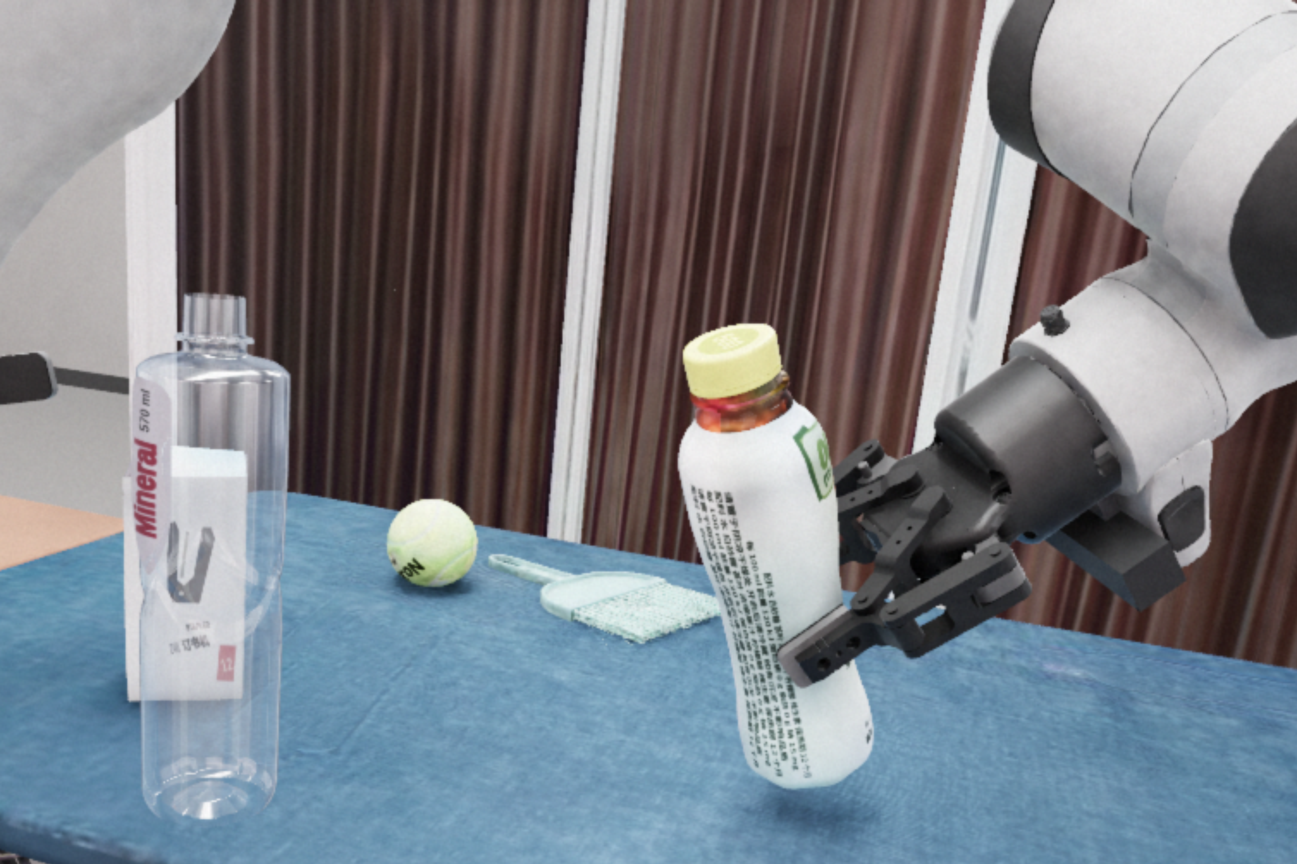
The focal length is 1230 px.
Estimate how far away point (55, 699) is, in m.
0.66
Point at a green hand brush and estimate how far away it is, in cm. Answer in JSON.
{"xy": [654, 615], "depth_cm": 87.8}
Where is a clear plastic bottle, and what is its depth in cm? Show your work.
Location: (215, 697)
Endpoints: (200, 827), (213, 294)
Apparent size = √((213 - 200)² + (827 - 294)²) = 533 px
Physical size ≈ 23.0 cm
Depth = focal length × physical size / apparent size = 1230 × 23.0 / 533 = 53.1 cm
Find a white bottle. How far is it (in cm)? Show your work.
Location: (793, 740)
Endpoints: (715, 596), (839, 571)
Apparent size = √((839 - 715)² + (596 - 571)²) = 126 px
Physical size ≈ 5.5 cm
Depth = focal length × physical size / apparent size = 1230 × 5.5 / 126 = 53.7 cm
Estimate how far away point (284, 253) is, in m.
1.17
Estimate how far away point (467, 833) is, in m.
0.56
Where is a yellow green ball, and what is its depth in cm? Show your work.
Location: (444, 530)
Endpoints: (387, 543), (477, 543)
Apparent size = 477 - 387 = 90 px
Physical size ≈ 6.6 cm
Depth = focal length × physical size / apparent size = 1230 × 6.6 / 90 = 90.2 cm
